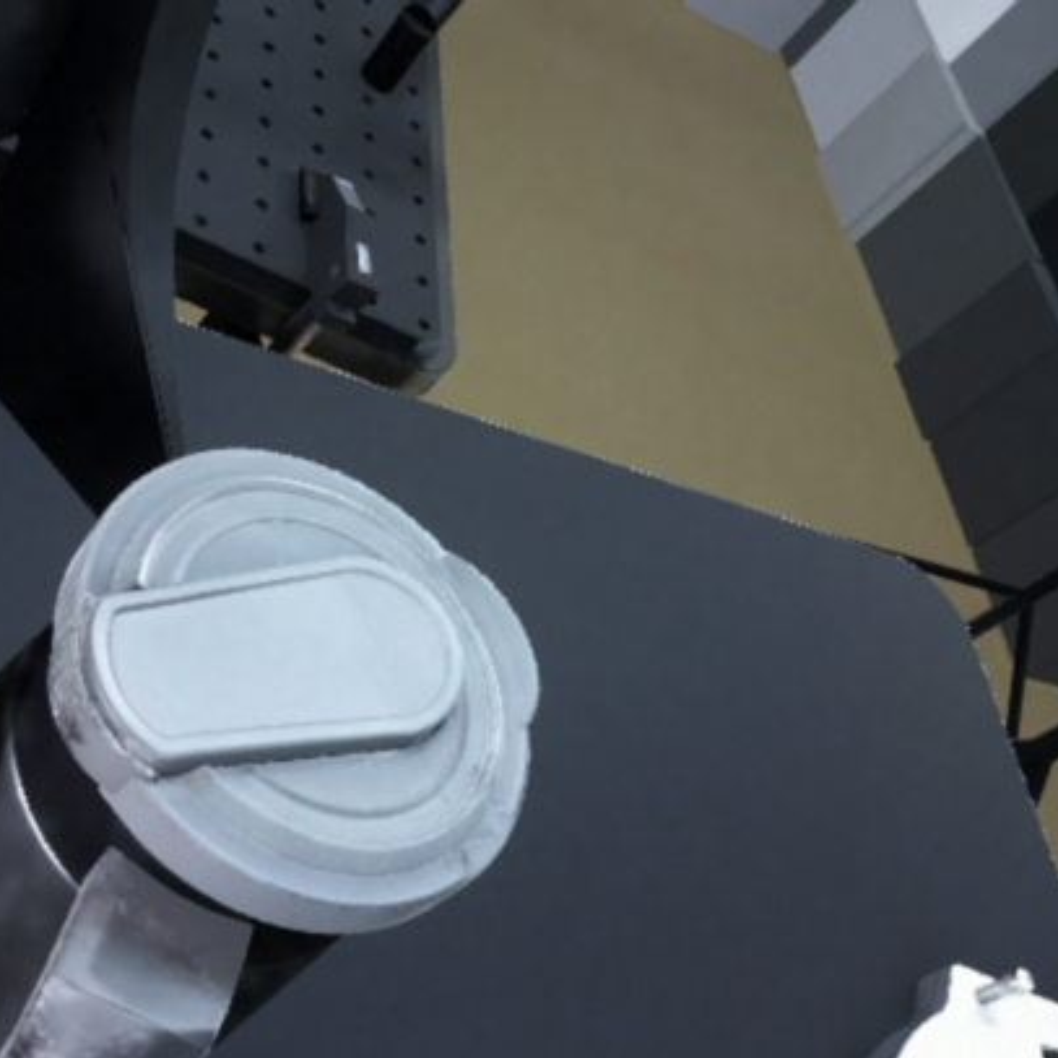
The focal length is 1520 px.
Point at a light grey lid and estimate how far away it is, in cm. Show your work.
Location: (224, 632)
Opposite edges: (86, 540), (498, 849)
Size in pixels = √((498 - 86)² + (849 - 540)²) = 515 px
Actual size ≈ 8.5 cm
Depth = focal length × actual size / size in pixels = 1520 × 8.5 / 515 = 25.1 cm
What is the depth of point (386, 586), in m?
0.262
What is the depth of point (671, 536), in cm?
74.1
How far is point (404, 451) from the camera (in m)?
0.664
